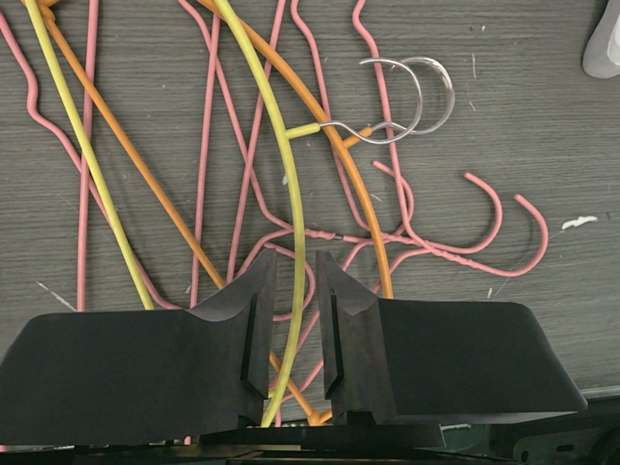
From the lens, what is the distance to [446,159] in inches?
7.65

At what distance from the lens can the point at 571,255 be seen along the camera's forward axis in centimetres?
21.7

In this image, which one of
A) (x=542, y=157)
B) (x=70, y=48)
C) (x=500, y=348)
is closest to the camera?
(x=500, y=348)

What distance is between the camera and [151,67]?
0.166 metres

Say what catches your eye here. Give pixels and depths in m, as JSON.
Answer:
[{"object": "thin pink wire hanger", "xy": [81, 253], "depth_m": 0.168}, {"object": "orange hanger", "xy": [48, 17], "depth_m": 0.149}, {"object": "yellow hanger", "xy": [294, 186], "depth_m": 0.154}]

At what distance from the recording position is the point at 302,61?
6.88 inches

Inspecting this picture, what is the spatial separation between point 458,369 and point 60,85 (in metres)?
0.216

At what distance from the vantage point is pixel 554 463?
212 millimetres

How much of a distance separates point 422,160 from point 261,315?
16.3 centimetres

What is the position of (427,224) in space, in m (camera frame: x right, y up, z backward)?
(0.089, 0.006, -0.200)

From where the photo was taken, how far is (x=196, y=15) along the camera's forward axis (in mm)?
159

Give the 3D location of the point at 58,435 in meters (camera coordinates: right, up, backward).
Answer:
(-0.025, -0.020, -0.026)

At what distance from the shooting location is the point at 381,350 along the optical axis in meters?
0.033

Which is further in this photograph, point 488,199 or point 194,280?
point 488,199

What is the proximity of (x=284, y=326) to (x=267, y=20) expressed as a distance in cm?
20.9

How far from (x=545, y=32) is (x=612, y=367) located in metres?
0.287

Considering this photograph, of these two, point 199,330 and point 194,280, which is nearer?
point 199,330

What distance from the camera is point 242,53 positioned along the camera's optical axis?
6.71 inches
